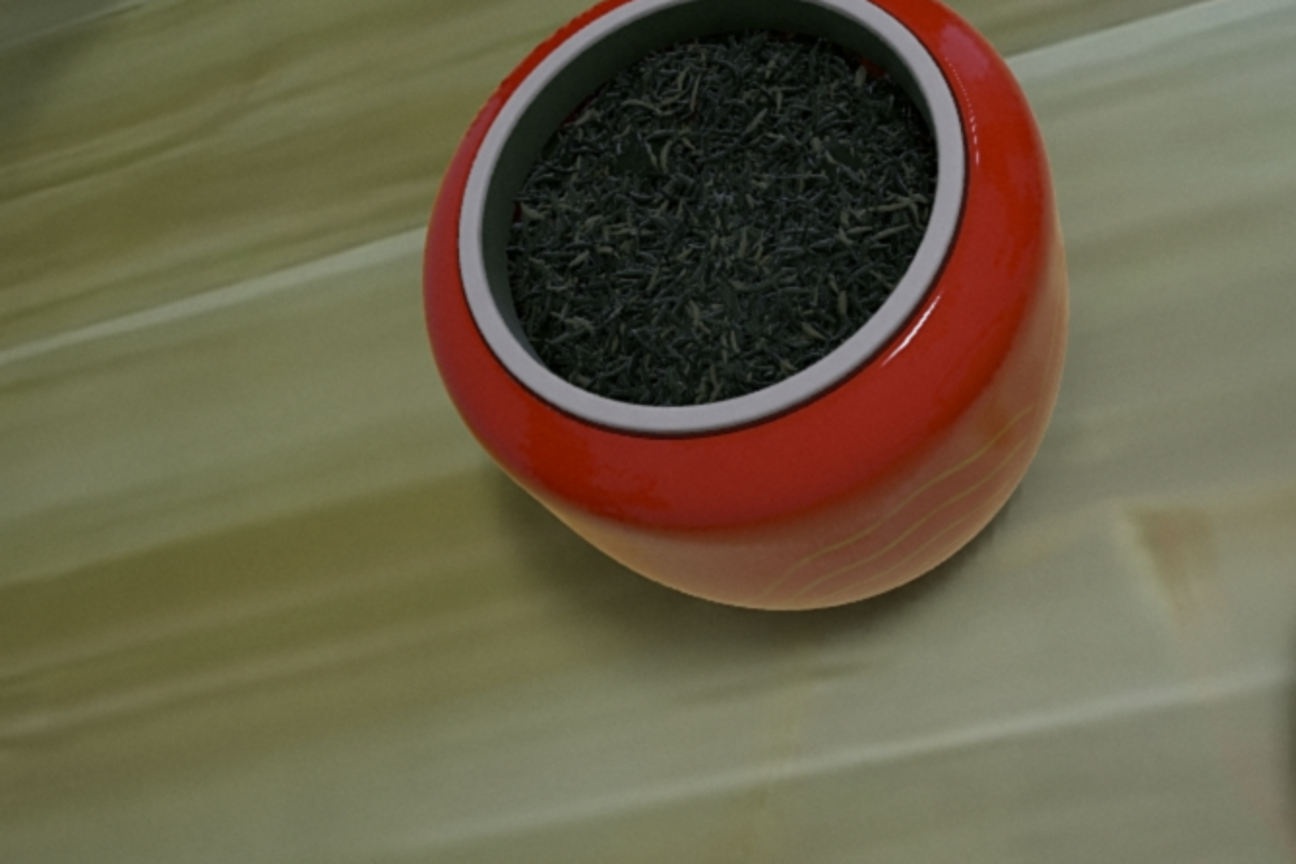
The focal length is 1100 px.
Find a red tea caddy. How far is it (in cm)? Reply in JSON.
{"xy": [762, 518], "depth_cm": 17.9}
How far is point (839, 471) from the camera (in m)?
0.176
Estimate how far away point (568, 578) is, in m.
0.278
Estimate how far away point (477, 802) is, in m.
0.260
